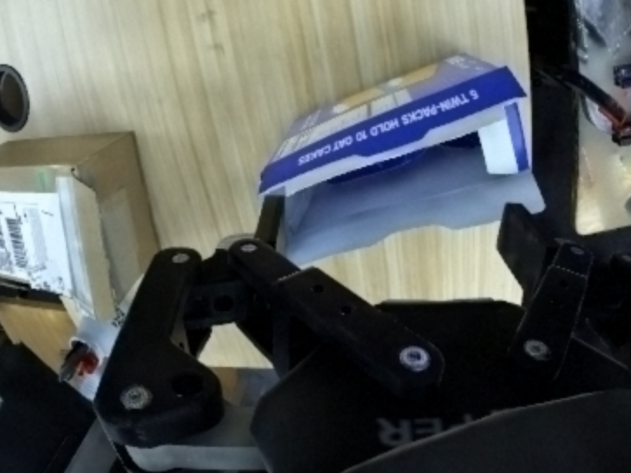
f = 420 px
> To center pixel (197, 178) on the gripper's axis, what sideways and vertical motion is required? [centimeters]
16.9 centimeters to the left, 8.8 centimeters down
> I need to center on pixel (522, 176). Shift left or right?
right
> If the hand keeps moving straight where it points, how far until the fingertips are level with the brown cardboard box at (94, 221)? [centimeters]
14.6 centimeters
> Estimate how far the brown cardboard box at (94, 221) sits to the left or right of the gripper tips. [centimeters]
23.8 centimeters to the left
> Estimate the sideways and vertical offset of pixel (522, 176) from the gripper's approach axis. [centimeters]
10.6 centimeters to the right, 1.9 centimeters down
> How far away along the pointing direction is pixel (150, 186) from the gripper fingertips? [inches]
10.6 inches
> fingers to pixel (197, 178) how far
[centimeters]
32.3 centimeters
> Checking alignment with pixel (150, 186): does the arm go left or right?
left
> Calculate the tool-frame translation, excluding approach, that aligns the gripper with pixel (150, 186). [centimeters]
23.2 centimeters to the left, 10.2 centimeters down
